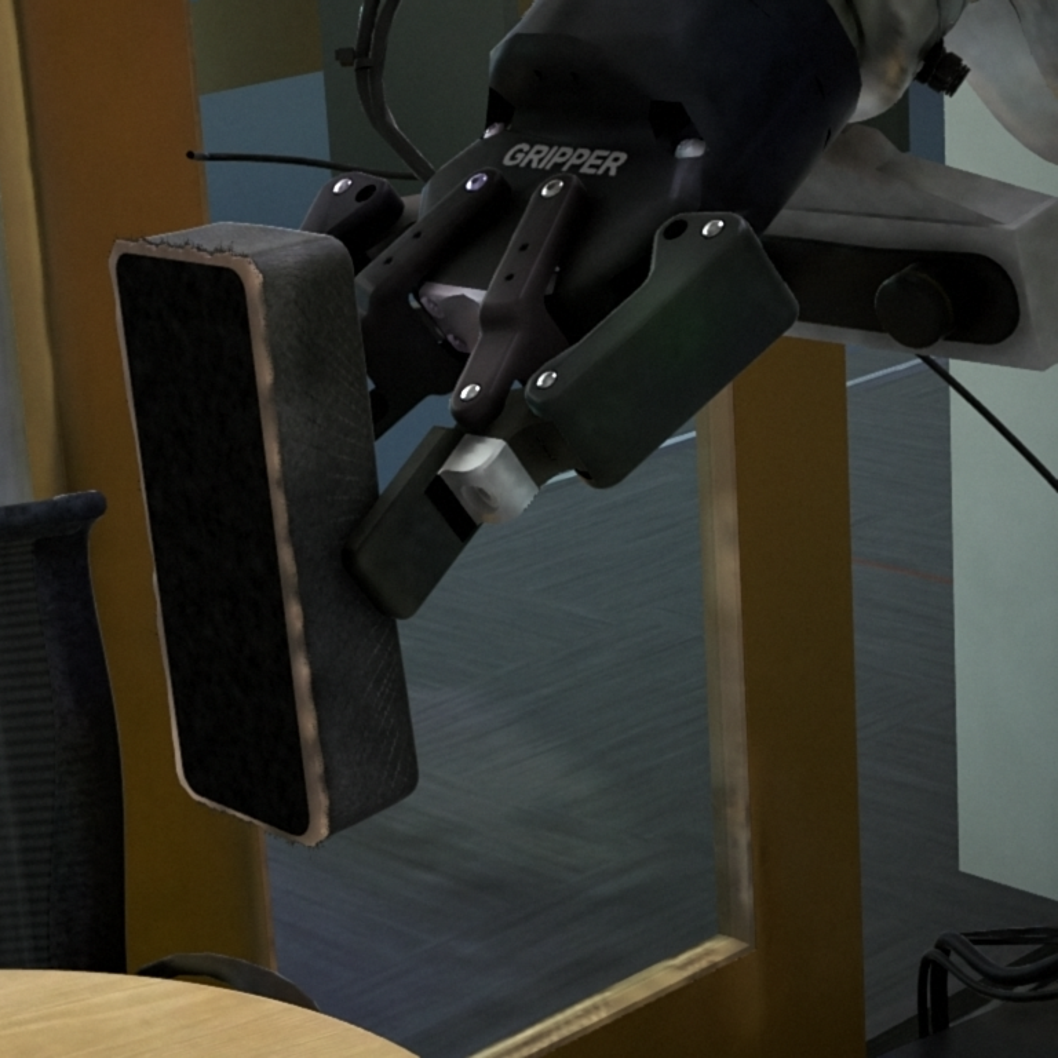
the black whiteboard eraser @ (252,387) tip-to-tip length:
0.13 m.
